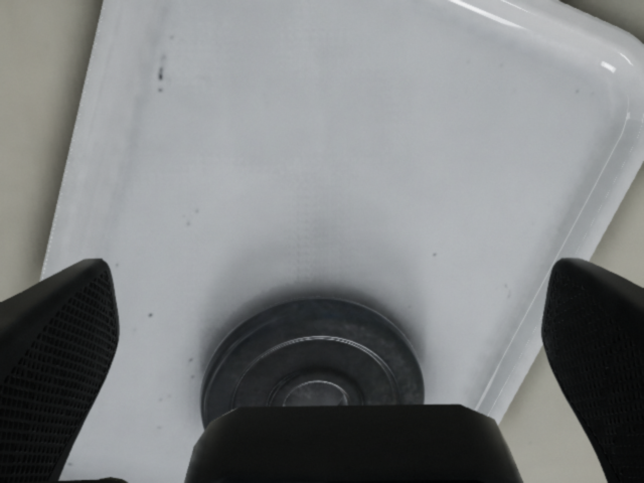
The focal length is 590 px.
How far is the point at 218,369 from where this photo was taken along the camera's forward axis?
22.9cm

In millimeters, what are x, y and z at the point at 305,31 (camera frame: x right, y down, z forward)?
(-6, -71, 200)

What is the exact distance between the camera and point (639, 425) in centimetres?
9.7

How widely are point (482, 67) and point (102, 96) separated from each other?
13.1 centimetres

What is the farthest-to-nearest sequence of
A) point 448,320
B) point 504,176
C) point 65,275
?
point 448,320 > point 504,176 > point 65,275

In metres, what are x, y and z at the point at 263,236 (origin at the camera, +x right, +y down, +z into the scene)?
(-0.022, -0.002, 0.226)

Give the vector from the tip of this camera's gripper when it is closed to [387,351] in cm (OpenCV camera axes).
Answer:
(2.4, 3.1, 9.9)

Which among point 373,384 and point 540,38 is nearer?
point 540,38

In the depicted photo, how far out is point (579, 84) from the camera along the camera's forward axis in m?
0.22

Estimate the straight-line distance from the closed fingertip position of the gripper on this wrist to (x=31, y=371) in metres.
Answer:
0.06

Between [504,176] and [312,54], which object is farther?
[504,176]

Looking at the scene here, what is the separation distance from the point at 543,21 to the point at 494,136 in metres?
0.04

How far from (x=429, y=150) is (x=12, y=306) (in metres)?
0.16

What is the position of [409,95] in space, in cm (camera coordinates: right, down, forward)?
(3.1, -5.2, 21.2)

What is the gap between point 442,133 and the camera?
0.22 m

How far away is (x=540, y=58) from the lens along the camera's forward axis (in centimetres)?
21.2

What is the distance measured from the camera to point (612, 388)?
0.11 meters

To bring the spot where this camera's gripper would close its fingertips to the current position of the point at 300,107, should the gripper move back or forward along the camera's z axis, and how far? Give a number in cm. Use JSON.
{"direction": "forward", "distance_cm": 7.6}

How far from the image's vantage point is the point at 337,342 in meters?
0.23

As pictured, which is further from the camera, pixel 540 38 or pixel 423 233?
pixel 423 233

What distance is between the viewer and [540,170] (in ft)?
0.75

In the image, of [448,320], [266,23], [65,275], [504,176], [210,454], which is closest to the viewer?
[210,454]

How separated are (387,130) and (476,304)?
84 mm

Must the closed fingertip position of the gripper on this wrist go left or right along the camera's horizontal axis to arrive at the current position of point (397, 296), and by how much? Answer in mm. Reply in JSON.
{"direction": "right", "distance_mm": 29}

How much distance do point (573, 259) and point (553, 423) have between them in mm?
182

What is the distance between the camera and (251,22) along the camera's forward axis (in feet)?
0.65

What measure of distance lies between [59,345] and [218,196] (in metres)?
0.12
